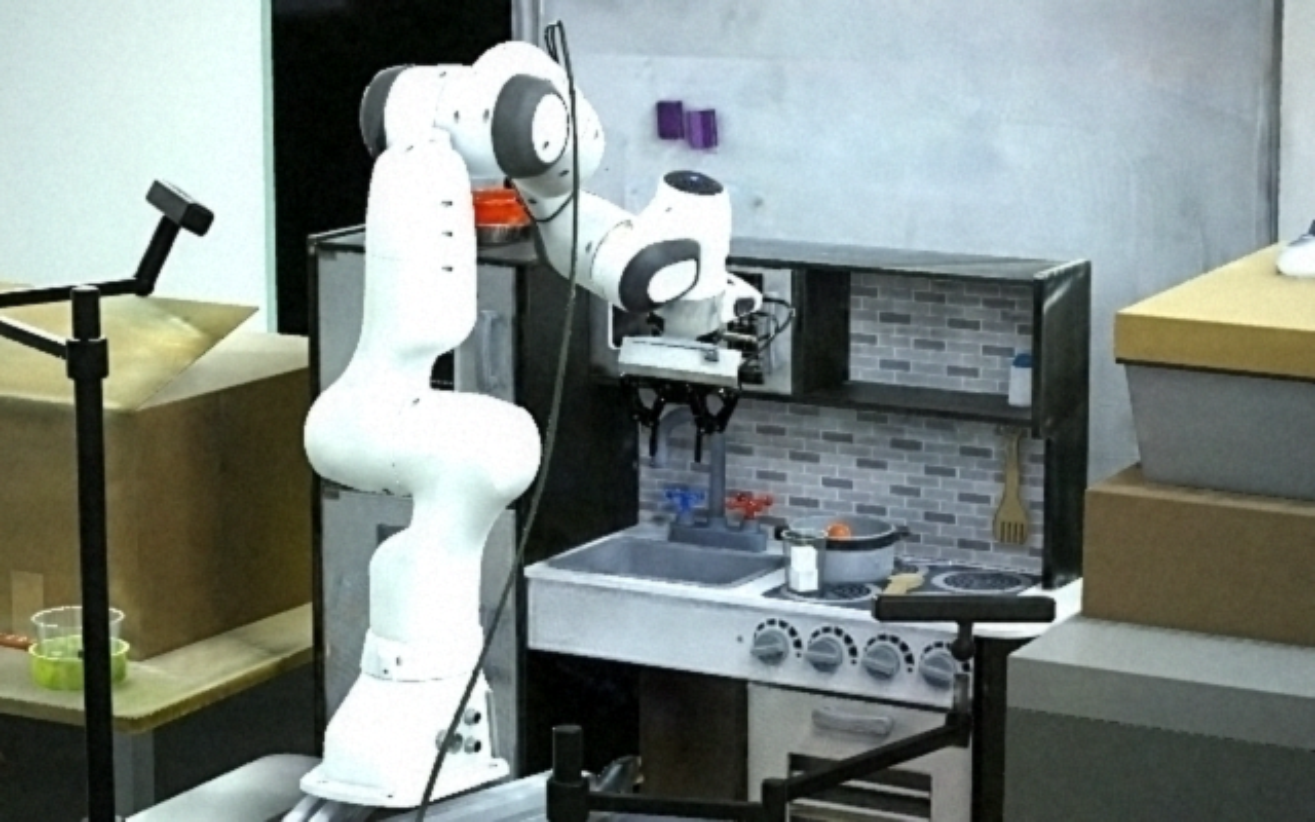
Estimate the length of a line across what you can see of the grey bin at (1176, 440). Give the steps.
Physical size ≈ 11.3 cm
Edge pixels: (1209, 489), (1221, 367)
Size in the image = √((1221 - 1209)² + (489 - 367)²) = 123 px
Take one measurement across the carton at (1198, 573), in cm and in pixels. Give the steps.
Physical size ≈ 12.8 cm
Edge pixels: (1191, 630), (1210, 489)
Size in the image = √((1210 - 1191)² + (630 - 489)²) = 142 px
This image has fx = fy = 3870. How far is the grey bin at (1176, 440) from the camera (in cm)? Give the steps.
Distance from the camera = focal length × physical size / size in the image = 3870 × 11.3 / 123 = 355.5 cm
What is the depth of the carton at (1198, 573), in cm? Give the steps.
Distance from the camera = focal length × physical size / size in the image = 3870 × 12.8 / 142 = 348.8 cm
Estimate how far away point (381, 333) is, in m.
3.83
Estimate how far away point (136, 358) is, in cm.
487.6
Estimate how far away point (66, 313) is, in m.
5.04
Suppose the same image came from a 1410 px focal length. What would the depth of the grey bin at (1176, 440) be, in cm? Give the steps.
Distance from the camera = focal length × physical size / size in the image = 1410 × 11.3 / 123 = 129.5 cm
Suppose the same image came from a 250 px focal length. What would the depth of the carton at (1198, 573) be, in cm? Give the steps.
Distance from the camera = focal length × physical size / size in the image = 250 × 12.8 / 142 = 22.5 cm
